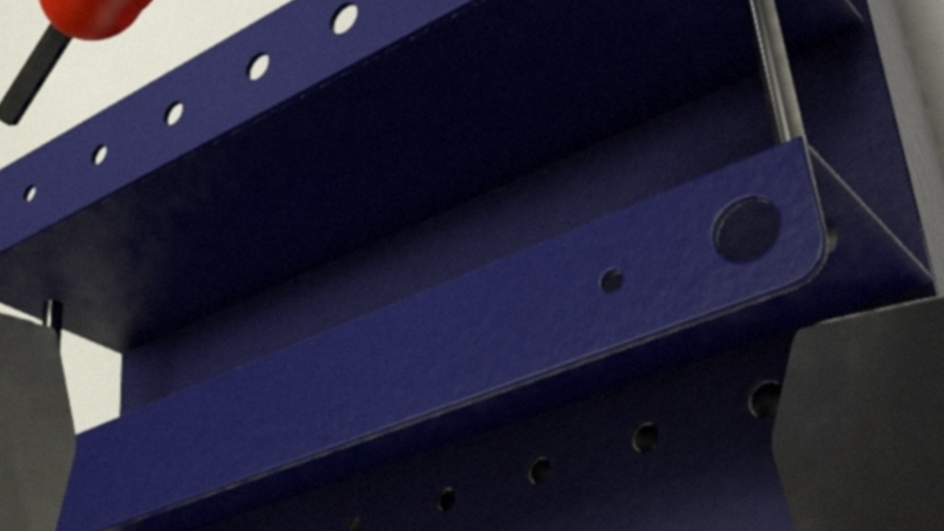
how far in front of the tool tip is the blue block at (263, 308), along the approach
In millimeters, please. 169
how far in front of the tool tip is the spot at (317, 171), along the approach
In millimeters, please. 154
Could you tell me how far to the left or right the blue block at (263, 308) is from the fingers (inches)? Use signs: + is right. -1.2
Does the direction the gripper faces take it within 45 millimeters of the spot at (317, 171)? No
